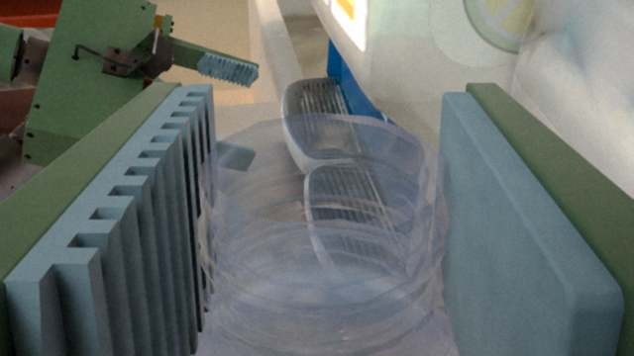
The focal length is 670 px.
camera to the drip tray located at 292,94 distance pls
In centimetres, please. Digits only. 119
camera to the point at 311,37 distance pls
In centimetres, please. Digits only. 166
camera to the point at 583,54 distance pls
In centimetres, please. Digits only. 51
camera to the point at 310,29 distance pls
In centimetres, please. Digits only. 170
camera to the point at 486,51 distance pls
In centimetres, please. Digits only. 65
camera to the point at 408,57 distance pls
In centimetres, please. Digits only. 64
